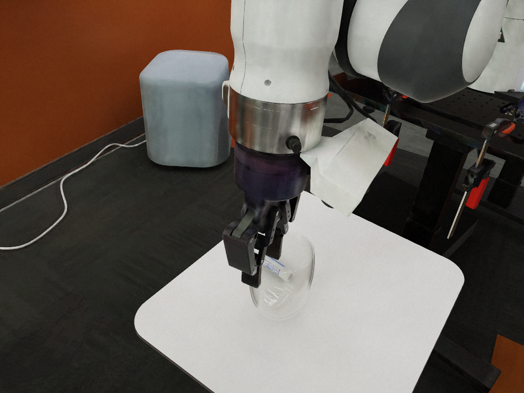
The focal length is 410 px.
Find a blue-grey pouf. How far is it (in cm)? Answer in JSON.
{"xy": [194, 106], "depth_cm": 177.2}
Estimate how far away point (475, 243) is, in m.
1.640
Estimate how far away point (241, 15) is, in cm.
30.5
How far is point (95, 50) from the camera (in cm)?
183.3
